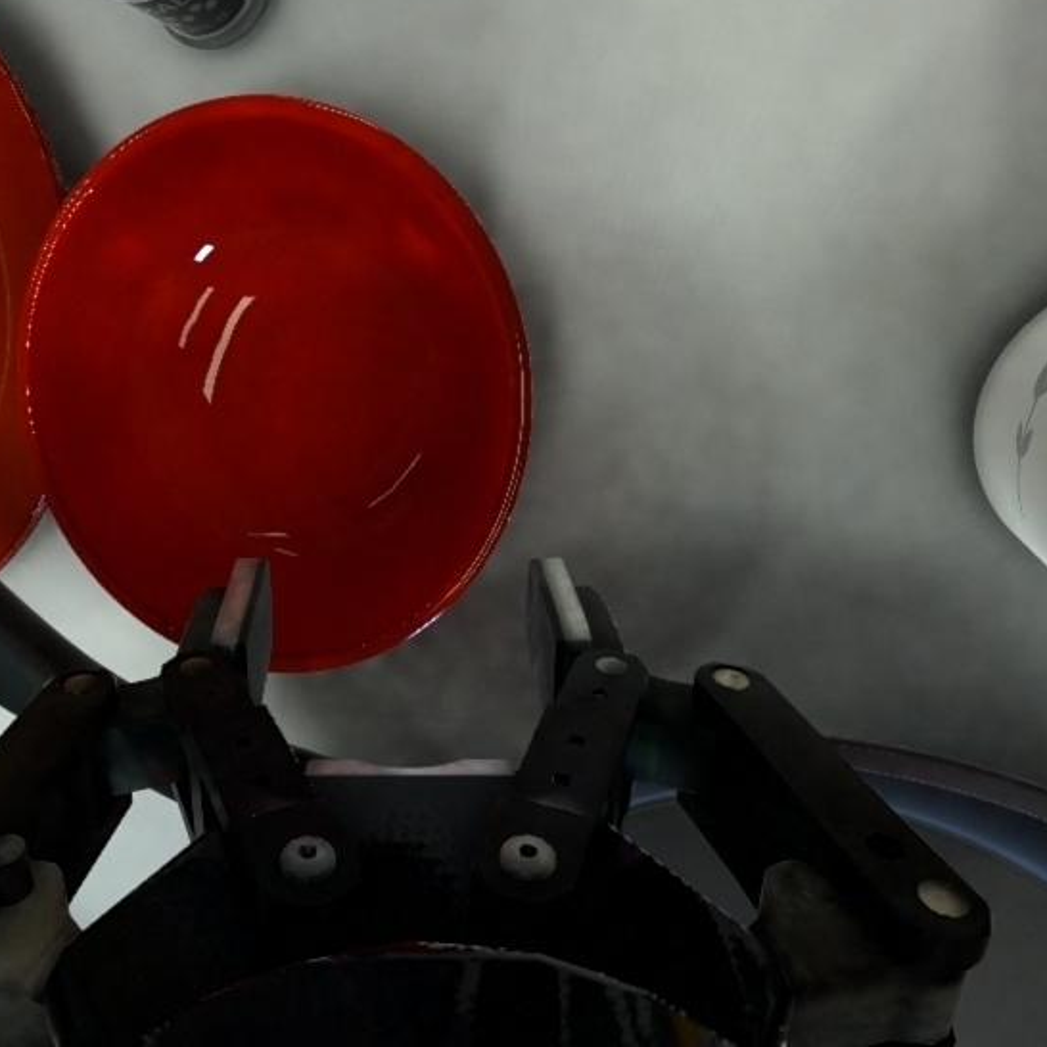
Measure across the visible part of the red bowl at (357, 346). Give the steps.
Physical span ≈ 16.1 cm
Opposite edges: (275, 94), (275, 673)
Span in pixels = 673 − 94 = 579 px
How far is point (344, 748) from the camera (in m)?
0.35
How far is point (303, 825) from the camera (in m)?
0.12
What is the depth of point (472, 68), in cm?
29.3
